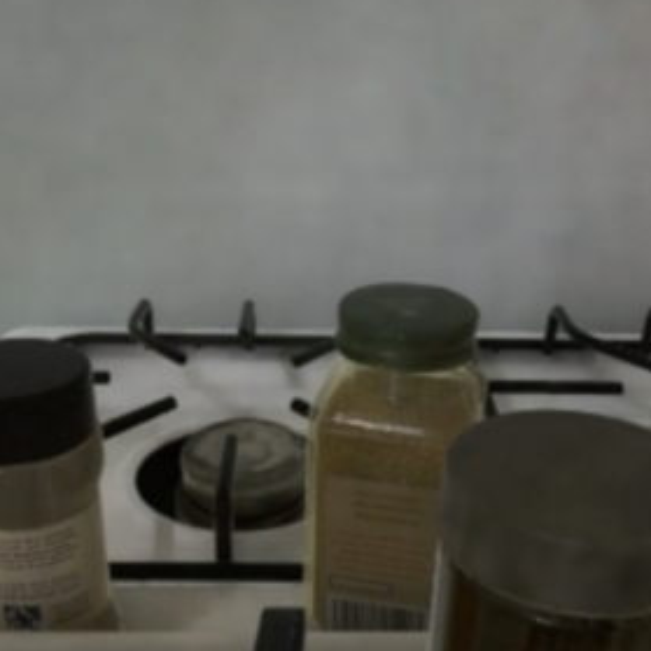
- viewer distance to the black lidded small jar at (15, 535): 25.3 cm
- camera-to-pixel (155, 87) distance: 55.9 cm
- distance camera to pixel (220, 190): 58.2 cm
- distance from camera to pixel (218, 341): 54.6 cm
